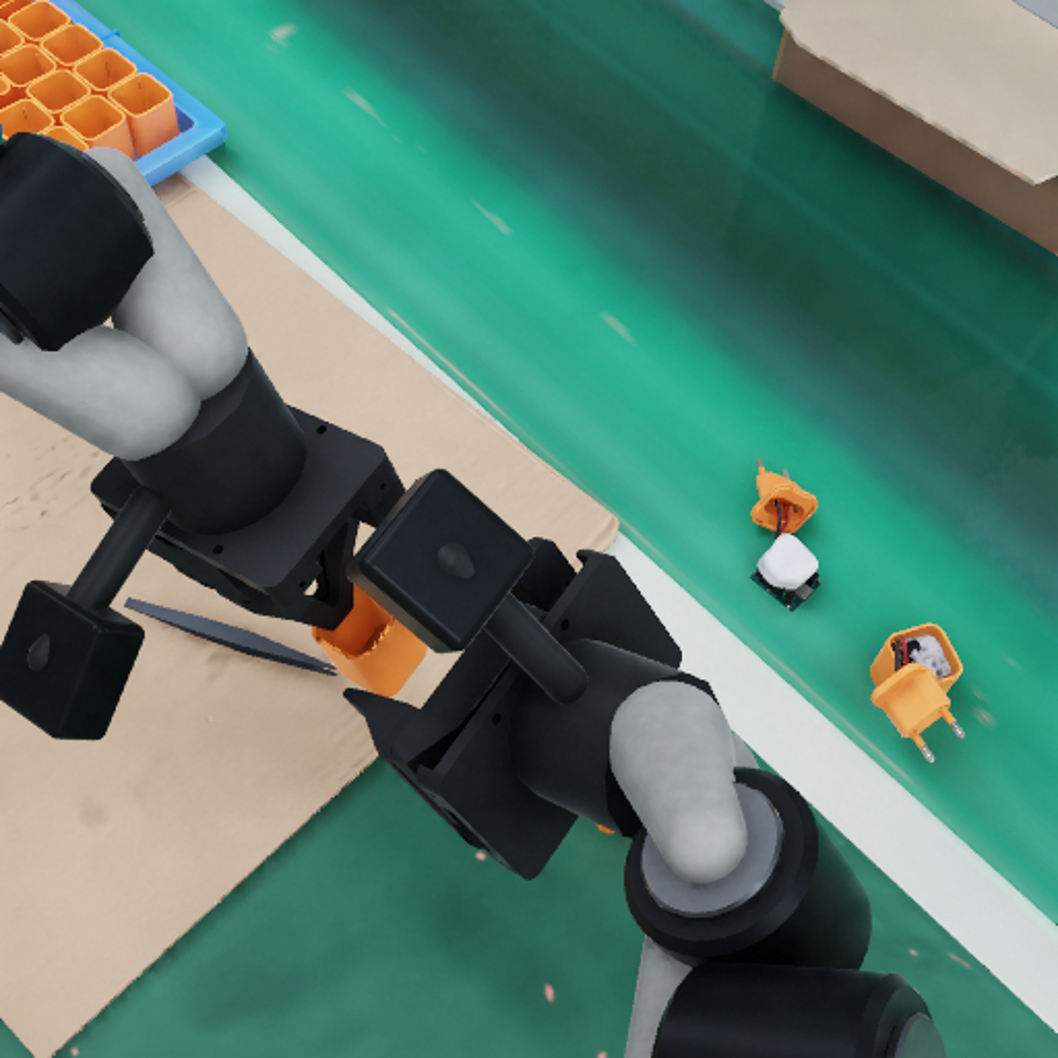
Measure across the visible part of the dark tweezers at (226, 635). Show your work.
Physical size ~ 11.3 cm
Edges: (126, 602), (330, 670)
Size in the image = sqrt((330 - 126)**2 + (670 - 602)**2) = 215 px
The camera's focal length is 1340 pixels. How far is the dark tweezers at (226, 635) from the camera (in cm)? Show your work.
Distance = focal length * physical size / size in the image = 1340 * 11.3 / 215 = 70.4 cm
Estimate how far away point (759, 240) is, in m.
0.87
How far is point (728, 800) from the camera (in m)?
0.37
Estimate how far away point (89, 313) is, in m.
0.41
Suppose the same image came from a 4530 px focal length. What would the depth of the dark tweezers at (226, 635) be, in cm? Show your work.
Distance = focal length * physical size / size in the image = 4530 * 11.3 / 215 = 238.1 cm
